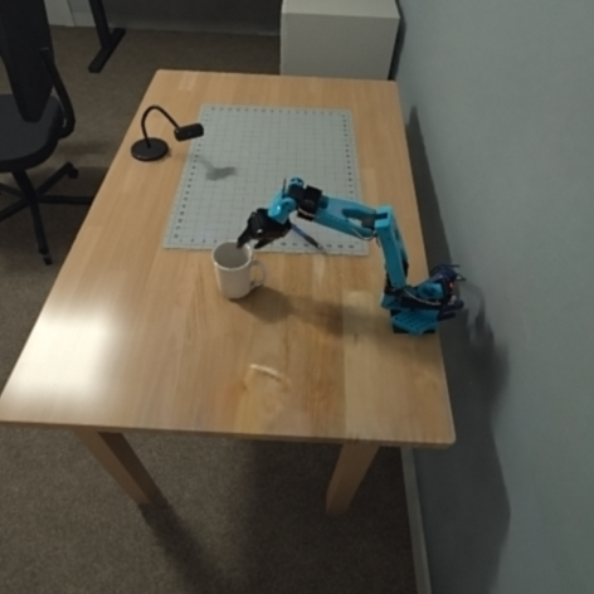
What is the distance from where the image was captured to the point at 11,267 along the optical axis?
1883 mm

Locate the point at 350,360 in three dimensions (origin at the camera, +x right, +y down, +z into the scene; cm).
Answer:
(9.7, 11.5, 83.5)

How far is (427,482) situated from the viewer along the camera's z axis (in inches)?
49.24

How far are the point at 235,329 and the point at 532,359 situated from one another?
1.691ft

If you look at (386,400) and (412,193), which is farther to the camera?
(412,193)

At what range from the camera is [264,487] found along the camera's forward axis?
1.40m

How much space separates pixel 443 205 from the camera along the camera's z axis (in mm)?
1211

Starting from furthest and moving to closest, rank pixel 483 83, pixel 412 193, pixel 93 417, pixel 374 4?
pixel 374 4
pixel 412 193
pixel 483 83
pixel 93 417

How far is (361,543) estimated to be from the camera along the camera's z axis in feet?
4.34

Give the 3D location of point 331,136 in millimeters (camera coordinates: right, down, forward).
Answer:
(98, -459, 1276)

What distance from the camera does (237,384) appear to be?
2.606 ft

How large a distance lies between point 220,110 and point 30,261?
1.15 m

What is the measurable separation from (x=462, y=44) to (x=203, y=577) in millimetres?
1552

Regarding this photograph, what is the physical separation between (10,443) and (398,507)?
4.041 feet

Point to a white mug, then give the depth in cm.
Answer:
[238, 273], 84.5 cm

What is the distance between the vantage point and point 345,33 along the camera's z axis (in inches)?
68.21

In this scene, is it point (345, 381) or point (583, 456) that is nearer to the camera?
point (583, 456)

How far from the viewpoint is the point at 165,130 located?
4.151 ft
